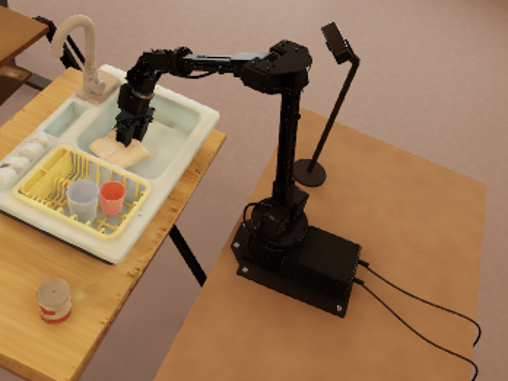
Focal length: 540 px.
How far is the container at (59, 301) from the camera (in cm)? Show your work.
Physical size: about 4.1 cm
Opposite edges: (39, 302), (69, 299)
Size in the image = sqrt((69 - 39)^2 + (302 - 299)^2) = 30 px
Depth = focal length * physical size / size in the image = 540 * 4.1 / 30 = 73.8 cm
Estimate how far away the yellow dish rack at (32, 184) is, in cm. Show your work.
Physical size: about 18.8 cm
Opposite edges: (33, 167), (134, 214)
Size in the image = sqrt((134 - 33)^2 + (214 - 167)^2) = 111 px
Depth = focal length * physical size / size in the image = 540 * 18.8 / 111 = 91.5 cm
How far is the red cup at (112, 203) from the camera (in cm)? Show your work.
Physical size: about 5.8 cm
Opposite edges: (112, 181), (112, 215)
Size in the image = 215 - 181 = 34 px
Depth = focal length * physical size / size in the image = 540 * 5.8 / 34 = 92.1 cm
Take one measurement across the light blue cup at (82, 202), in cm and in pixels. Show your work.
Physical size: about 4.3 cm
Opposite edges: (68, 202), (97, 202)
Size in the image = 97 - 68 = 29 px
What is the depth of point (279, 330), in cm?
90.1
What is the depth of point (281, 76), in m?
0.740
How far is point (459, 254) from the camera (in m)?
1.086
